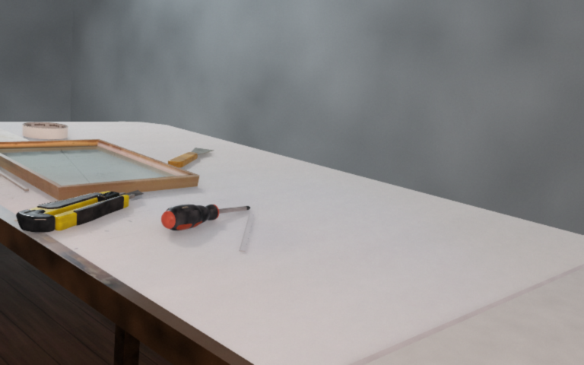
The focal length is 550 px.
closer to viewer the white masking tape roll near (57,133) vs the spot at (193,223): the spot at (193,223)
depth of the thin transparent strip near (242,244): 592 millimetres
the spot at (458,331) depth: 430 millimetres
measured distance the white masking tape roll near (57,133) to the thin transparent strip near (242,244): 664 millimetres
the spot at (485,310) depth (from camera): 482 millimetres
